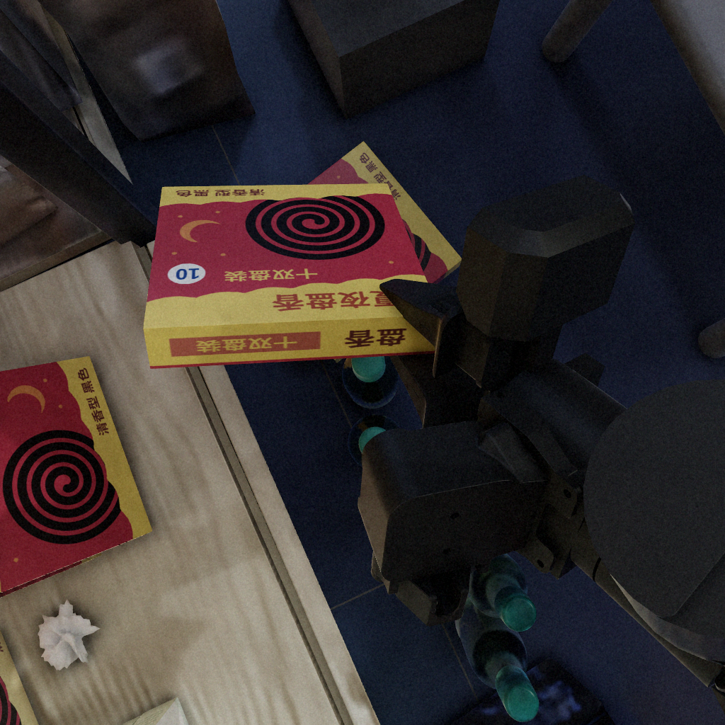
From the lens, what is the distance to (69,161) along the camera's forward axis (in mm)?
386

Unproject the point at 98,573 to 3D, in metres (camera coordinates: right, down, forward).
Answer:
(-0.186, 0.148, 0.492)

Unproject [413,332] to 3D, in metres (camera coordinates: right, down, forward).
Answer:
(0.024, -0.014, 0.321)

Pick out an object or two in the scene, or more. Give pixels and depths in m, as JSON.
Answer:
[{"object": "red yellow coil box", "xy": [239, 292], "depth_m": 0.321}]

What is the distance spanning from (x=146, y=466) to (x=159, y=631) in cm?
11.5

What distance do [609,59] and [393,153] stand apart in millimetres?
215

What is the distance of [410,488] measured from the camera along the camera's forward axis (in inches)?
8.85

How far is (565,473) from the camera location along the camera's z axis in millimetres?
233

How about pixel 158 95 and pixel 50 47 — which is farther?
pixel 158 95

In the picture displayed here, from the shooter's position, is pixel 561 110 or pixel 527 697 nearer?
pixel 527 697

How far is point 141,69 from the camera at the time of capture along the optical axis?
54.1 cm

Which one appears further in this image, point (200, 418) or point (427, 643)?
point (427, 643)

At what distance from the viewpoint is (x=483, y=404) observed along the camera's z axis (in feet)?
0.828

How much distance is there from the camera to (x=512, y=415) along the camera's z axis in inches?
9.68

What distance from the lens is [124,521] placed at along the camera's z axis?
467 mm

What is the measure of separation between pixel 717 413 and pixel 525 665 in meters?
0.366

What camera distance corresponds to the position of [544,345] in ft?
0.851

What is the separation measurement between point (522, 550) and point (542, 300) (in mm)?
98
